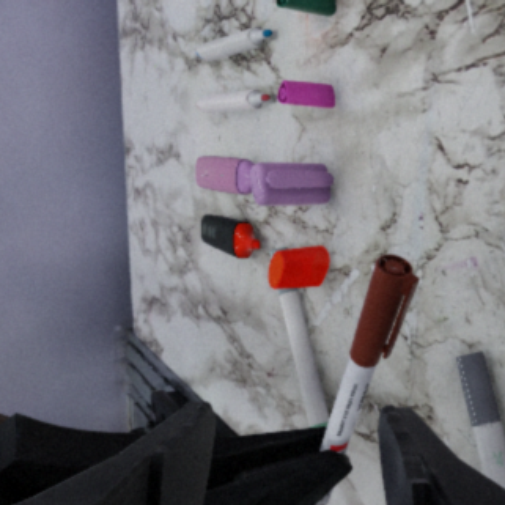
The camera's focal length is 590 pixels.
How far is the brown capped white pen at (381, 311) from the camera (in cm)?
17.8
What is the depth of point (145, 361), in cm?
72.9
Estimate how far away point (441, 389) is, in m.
0.287
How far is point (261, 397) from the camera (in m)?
0.456
